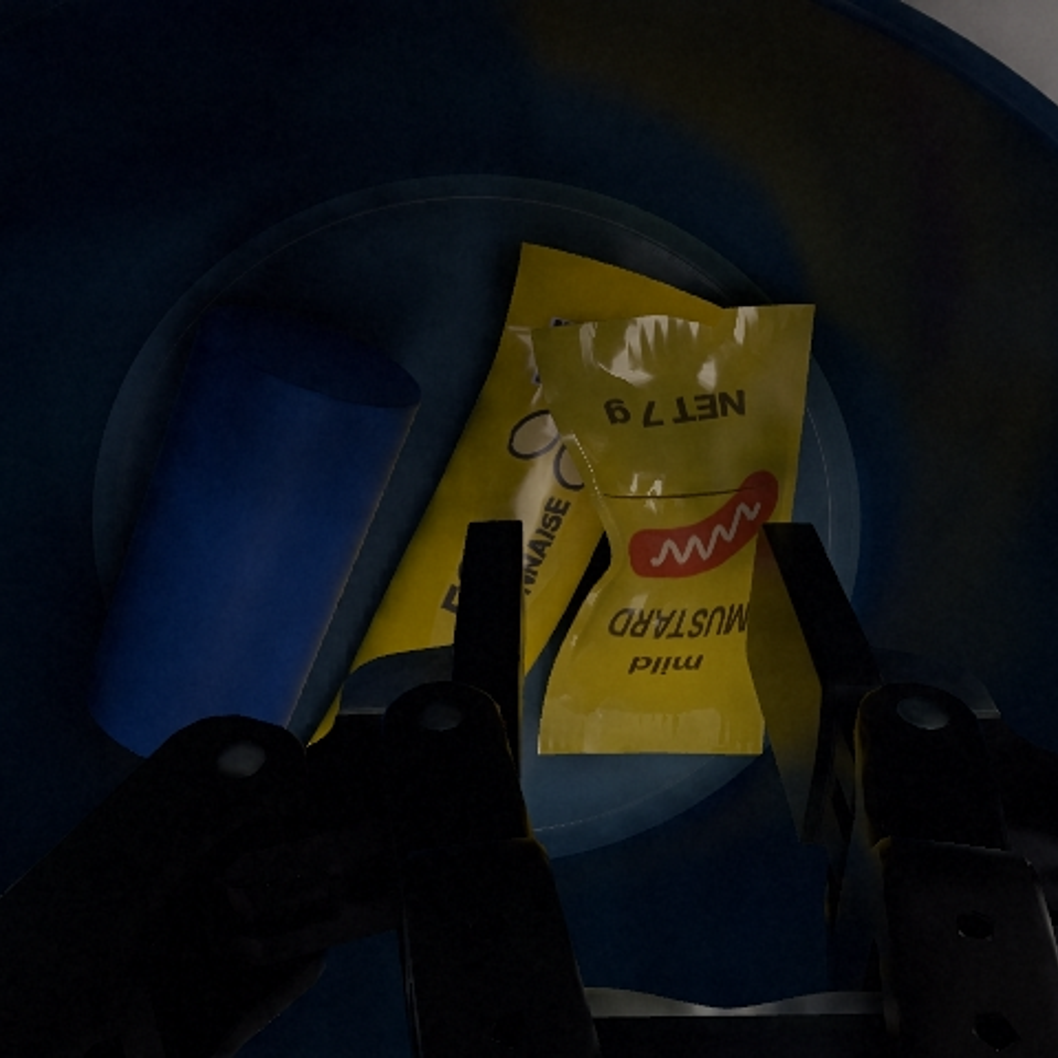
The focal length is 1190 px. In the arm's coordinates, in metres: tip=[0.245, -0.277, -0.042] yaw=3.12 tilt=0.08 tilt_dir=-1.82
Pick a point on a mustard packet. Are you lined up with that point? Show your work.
Mustard packet: at (635, 424)
Going straight down, the gripper lands at: (625, 541)
Gap right in the picture ≈ 0.001 m
Gap up in the picture ≈ 0.018 m
Picture right, in the arm's axes = (cos(yaw), sin(yaw)) = (cos(3.12), sin(3.12)) = (-1.000, 0.022)
Picture up, in the arm's axes = (-sin(yaw), cos(yaw)) = (-0.022, -1.000)
Move = gap right × picture right + gap up × picture up = 0.001 × (-1.000, 0.022) + 0.018 × (-0.022, -1.000) = (-0.001, -0.018) m
Goal = tip + move = (0.245, -0.277) + (-0.001, -0.018) = (0.244, -0.295) m
Distance to move = √((-0.001)² + (-0.018)²) = 0.018 m
Lined up (within 0.02 m)? 0.018 < 0.02, so yes
